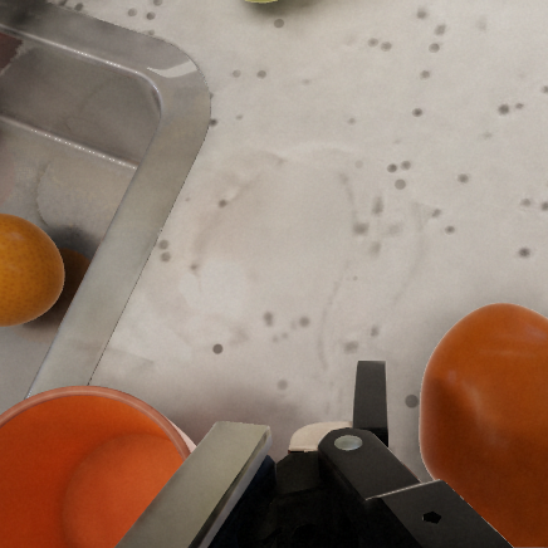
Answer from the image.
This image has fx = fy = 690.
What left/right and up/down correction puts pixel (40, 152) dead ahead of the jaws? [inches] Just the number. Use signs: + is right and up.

(-6.8, +1.5)

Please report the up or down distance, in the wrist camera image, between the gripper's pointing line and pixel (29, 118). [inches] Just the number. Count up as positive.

+2.0

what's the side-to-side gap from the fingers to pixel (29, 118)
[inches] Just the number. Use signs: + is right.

-7.0

